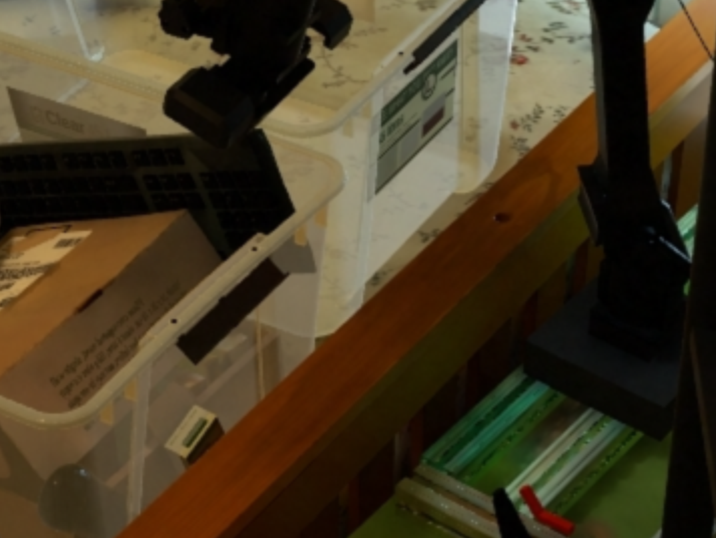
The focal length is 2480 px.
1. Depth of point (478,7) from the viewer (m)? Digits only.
2.17
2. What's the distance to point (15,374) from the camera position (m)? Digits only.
1.92
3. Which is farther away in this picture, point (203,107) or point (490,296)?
point (490,296)
